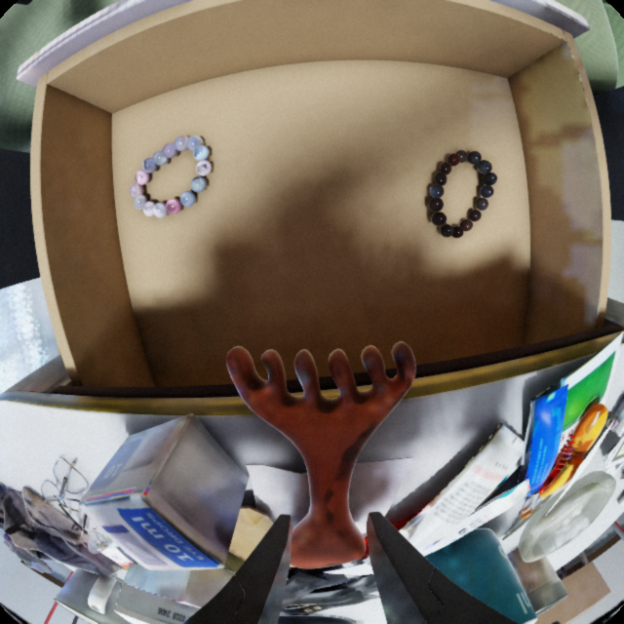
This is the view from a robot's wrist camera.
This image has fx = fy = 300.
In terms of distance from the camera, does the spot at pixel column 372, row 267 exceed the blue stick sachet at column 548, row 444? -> Yes
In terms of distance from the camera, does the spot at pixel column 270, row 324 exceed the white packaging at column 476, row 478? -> Yes
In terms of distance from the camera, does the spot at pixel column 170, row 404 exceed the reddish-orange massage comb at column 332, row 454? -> Yes
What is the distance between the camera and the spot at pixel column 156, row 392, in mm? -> The spot at pixel column 156, row 392 sits about 147 millimeters away.
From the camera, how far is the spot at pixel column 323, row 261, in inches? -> Looks like 9.4 inches.
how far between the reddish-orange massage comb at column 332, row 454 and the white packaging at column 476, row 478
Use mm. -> Roughly 84 millimeters.
